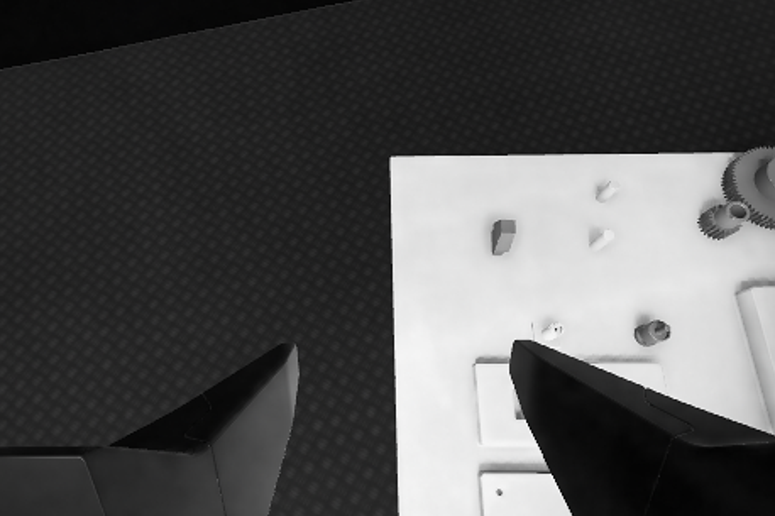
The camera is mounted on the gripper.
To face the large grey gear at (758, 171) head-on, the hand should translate 26.9 cm right and 3.2 cm up.
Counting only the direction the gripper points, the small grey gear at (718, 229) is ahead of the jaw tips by 18.5 cm.
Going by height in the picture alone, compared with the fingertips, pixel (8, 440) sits lower.
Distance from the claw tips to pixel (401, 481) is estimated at 16.4 cm.
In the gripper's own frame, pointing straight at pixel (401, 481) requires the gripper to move down.
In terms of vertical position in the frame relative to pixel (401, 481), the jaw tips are further up.
